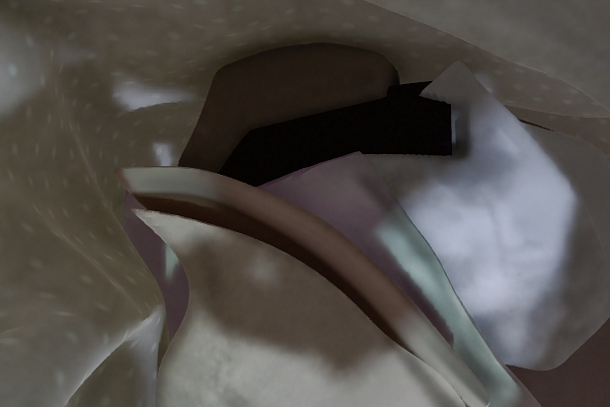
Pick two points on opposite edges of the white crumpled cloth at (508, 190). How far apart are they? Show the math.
Actual size ≈ 13.1 cm
Edges: (434, 80), (599, 327)
Size in pixels = √((599 - 434)² + (327 - 80)²) = 297 px
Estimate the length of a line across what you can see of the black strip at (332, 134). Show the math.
Actual size ≈ 10.6 cm
Edges: (232, 151), (450, 116)
Size in pixels = √((450 - 232)² + (151 - 116)²) = 221 px
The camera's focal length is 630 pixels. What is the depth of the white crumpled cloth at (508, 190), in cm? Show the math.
Distance = focal length · actual size / size in pixels = 630 · 13.1 / 297 = 27.8 cm
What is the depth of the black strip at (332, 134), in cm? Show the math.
Distance = focal length · actual size / size in pixels = 630 · 10.6 / 221 = 30.2 cm
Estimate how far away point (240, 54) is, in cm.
30.3
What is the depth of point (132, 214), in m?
0.339
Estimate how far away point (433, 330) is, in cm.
23.6
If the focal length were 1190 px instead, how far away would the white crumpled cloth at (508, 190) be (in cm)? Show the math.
Distance = focal length · actual size / size in pixels = 1190 · 13.1 / 297 = 52.5 cm
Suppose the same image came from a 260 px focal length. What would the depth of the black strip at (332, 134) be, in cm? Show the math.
Distance = focal length · actual size / size in pixels = 260 · 10.6 / 221 = 12.5 cm
